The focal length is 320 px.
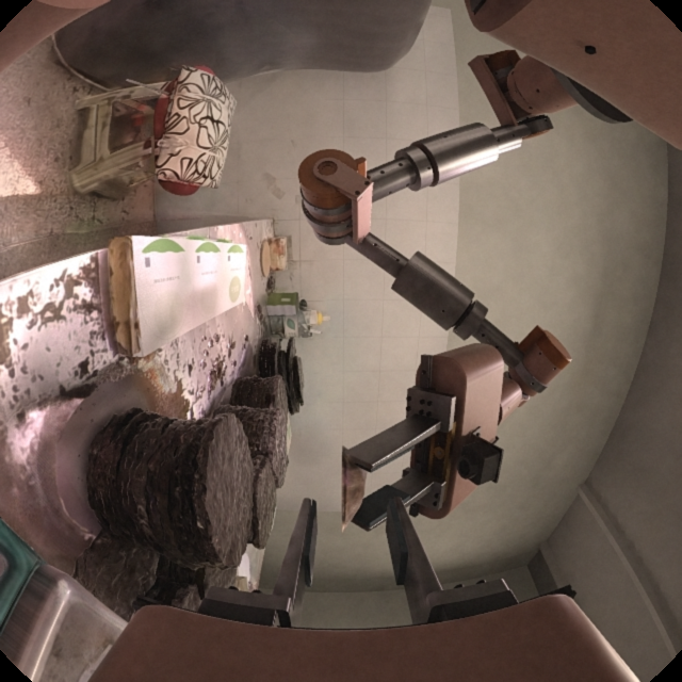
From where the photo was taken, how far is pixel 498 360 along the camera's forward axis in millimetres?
256

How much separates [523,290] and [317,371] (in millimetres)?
1239

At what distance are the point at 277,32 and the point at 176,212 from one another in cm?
100.7

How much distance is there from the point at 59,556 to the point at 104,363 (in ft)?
0.841

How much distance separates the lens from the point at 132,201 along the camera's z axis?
1149 millimetres

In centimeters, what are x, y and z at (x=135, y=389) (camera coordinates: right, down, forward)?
(-31.4, 7.4, 41.1)

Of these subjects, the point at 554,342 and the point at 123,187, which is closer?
the point at 554,342

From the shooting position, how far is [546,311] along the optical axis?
1589 millimetres

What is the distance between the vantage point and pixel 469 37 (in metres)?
1.009

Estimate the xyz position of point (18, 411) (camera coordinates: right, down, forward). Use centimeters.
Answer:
(-31.2, 6.9, 18.7)

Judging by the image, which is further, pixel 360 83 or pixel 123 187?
pixel 360 83

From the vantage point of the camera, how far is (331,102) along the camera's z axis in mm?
1192

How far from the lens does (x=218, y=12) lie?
518 mm

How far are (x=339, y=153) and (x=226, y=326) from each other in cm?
64.7

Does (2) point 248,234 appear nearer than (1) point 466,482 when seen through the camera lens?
No

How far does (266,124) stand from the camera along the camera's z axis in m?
1.227

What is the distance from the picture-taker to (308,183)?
0.956 ft

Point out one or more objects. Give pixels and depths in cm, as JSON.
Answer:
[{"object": "white patterned cushion", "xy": [189, 152], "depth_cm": 75.2}]
